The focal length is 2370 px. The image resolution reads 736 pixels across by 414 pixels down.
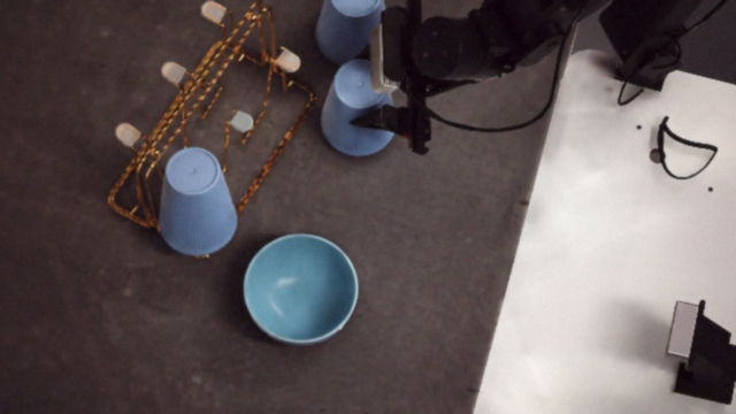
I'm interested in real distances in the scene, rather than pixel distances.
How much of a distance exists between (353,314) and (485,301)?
143 mm

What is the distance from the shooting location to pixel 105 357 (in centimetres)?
251.9

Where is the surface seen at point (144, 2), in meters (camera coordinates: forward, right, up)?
(2.656, -0.250, 0.228)

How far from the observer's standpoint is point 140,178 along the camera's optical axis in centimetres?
242.9

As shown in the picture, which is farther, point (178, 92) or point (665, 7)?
point (178, 92)

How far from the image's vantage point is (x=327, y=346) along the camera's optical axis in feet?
8.299

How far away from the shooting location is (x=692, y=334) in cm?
241.4

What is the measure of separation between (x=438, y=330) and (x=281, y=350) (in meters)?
0.170

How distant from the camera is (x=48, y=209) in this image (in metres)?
2.572

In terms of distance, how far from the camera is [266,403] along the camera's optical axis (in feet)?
8.224

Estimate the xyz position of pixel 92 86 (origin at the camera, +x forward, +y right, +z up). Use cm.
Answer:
(262.1, -30.4, 13.3)

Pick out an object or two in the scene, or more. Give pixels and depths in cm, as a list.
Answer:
- gold wire cup rack (216, 12): 249.7 cm
- blue bowl (306, 270): 254.5 cm
- blue cup (201, 230): 247.1 cm

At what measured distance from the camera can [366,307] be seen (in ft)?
8.351

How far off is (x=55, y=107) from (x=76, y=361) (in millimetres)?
292

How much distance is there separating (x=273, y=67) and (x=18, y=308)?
1.264 feet

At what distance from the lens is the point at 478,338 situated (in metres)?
2.538
